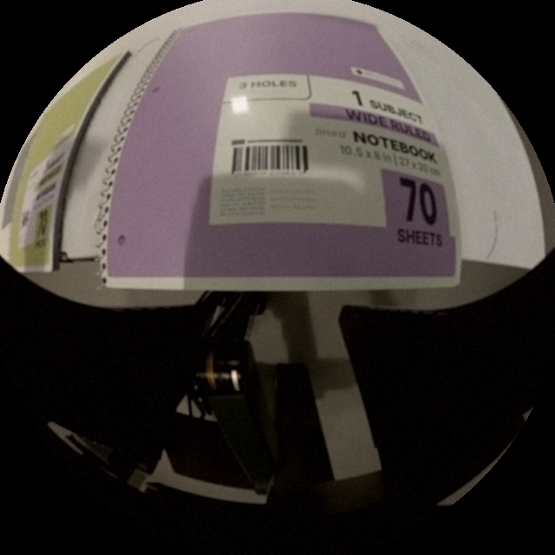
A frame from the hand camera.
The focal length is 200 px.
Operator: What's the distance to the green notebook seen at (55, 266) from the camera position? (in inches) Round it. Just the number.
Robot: 3
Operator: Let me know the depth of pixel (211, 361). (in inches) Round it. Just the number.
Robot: 12
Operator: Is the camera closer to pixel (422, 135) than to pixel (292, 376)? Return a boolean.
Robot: True
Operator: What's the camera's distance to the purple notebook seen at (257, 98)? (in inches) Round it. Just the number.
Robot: 3
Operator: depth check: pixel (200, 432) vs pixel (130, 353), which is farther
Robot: pixel (200, 432)
